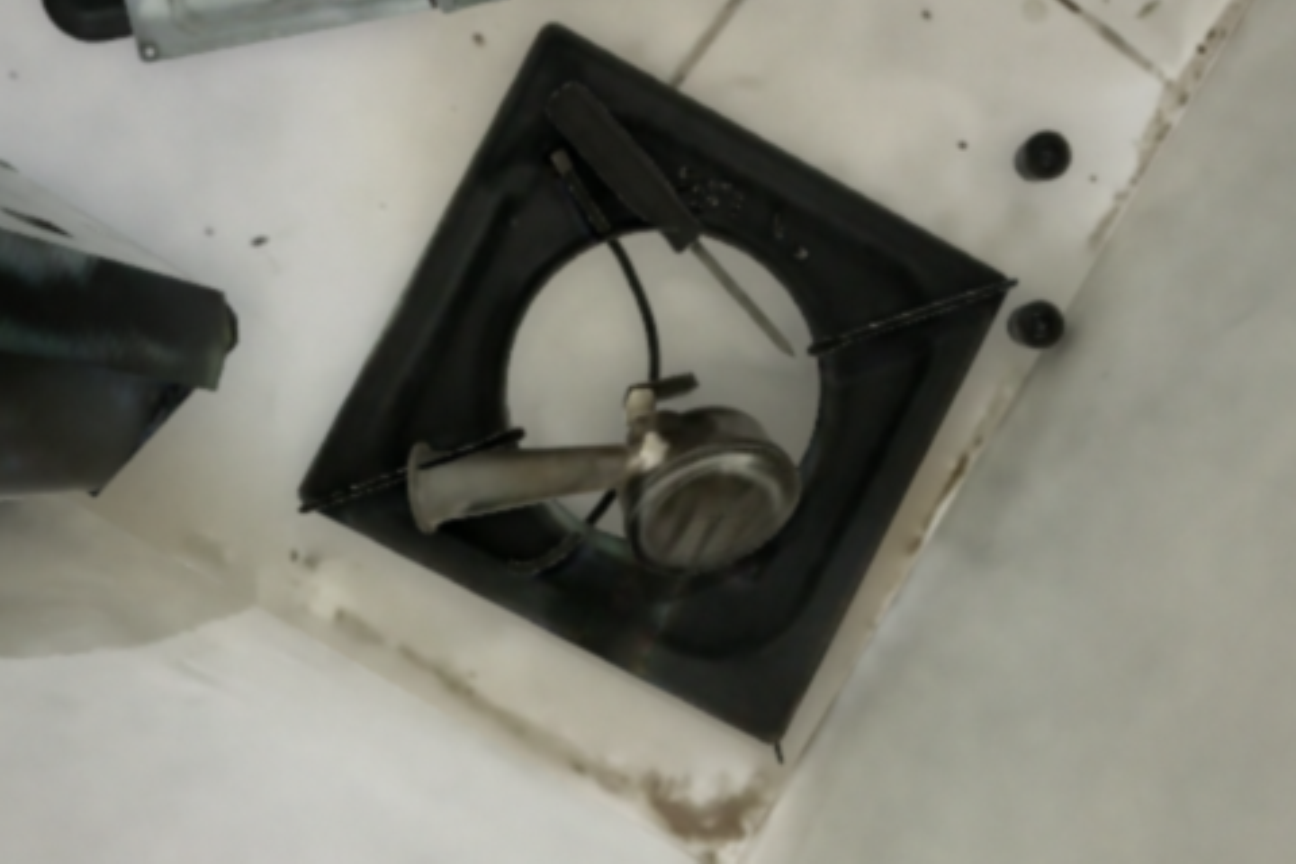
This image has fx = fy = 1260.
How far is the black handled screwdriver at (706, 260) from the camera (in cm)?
49.9
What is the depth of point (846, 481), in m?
0.525
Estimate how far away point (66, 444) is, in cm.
41.7
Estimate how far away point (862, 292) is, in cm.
52.5
